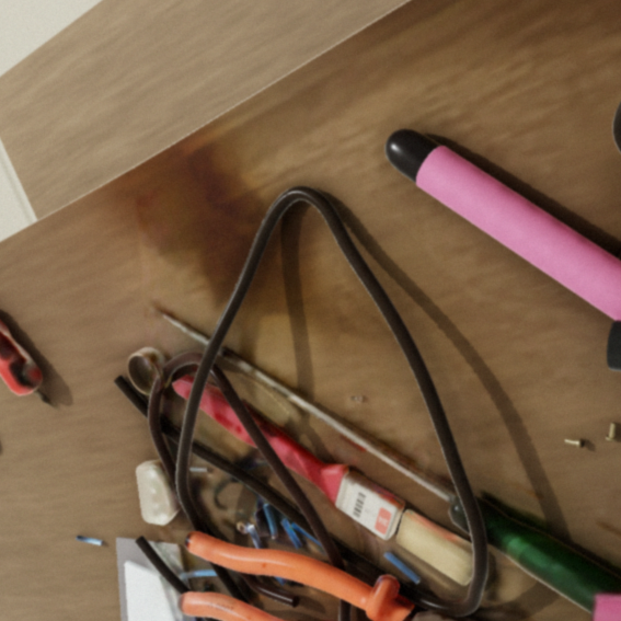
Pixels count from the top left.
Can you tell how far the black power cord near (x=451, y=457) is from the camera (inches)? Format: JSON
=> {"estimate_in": 16.7}
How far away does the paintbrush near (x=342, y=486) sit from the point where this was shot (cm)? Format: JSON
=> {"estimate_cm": 49.1}
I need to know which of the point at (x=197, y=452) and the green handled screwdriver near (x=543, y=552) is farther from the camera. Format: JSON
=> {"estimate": "point at (x=197, y=452)"}
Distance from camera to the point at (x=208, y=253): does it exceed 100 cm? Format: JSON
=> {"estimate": false}
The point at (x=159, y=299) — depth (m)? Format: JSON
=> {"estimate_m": 0.537}
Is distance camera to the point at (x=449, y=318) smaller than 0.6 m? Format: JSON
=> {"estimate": true}
